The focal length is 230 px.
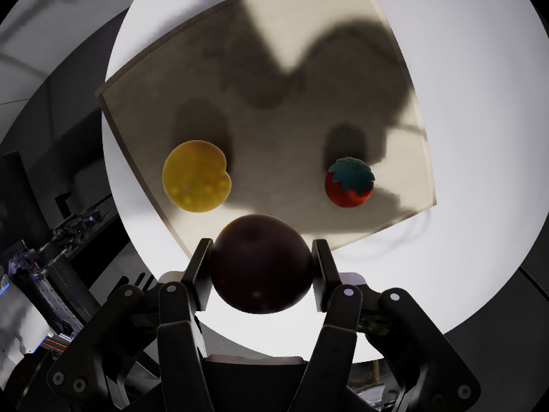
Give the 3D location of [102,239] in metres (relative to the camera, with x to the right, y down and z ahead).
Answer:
(-0.447, 0.088, 0.466)

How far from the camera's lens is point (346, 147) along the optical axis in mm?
199

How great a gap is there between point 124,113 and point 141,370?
0.56 metres

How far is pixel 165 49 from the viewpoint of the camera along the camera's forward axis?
15.9 centimetres

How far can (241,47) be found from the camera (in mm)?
162

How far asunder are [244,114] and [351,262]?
0.839 ft

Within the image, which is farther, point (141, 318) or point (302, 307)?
point (302, 307)

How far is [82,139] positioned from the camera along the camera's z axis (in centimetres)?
93.0

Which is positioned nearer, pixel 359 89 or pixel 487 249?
pixel 359 89

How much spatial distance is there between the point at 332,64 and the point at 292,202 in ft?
0.45

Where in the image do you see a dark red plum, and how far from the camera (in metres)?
[279,271], 0.090 metres

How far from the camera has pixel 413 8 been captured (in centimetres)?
16.8

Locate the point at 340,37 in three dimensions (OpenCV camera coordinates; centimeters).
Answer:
(5.9, -14.9, 15.6)

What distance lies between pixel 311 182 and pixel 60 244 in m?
0.47

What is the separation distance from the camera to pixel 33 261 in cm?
20.3

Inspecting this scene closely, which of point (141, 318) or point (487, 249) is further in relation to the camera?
point (487, 249)

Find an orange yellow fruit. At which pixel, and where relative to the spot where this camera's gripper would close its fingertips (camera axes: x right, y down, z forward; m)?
(205,182), offset (-0.046, -0.043, 0.036)

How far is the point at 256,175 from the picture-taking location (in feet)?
0.69

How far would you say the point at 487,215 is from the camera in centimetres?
28.8

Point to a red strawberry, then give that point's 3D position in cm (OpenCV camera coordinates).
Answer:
[349,187], at (5.9, -1.4, 17.1)
